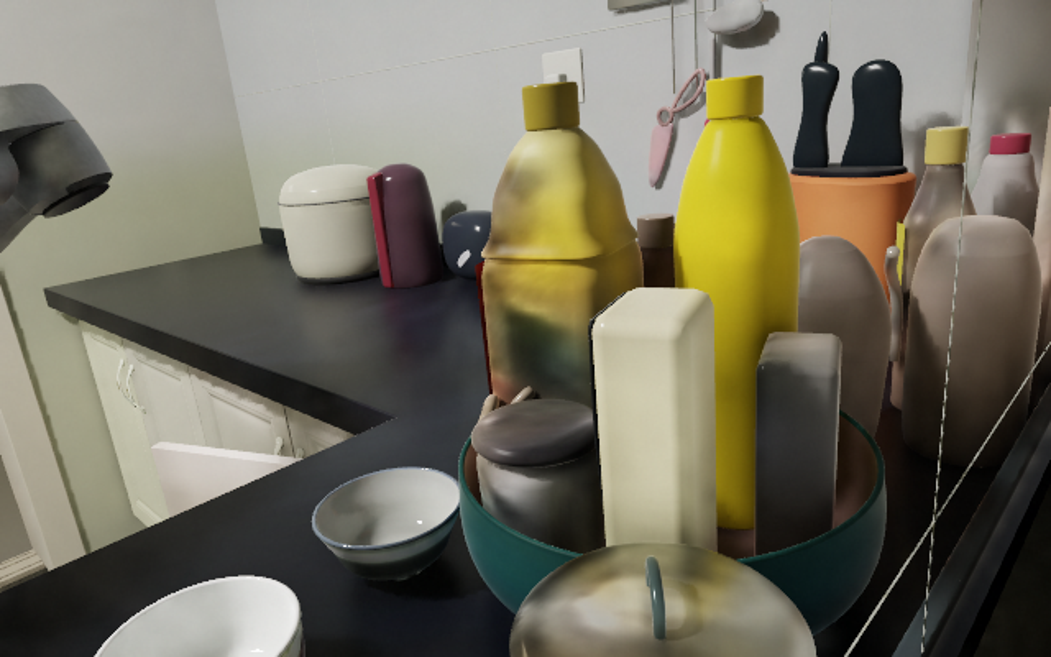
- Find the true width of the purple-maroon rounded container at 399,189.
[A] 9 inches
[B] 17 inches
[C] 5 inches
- [C] 5 inches
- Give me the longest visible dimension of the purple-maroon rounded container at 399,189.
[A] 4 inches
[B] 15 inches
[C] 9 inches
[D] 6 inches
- [C] 9 inches
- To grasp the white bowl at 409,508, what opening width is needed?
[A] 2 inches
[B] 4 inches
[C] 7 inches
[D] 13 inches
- [B] 4 inches
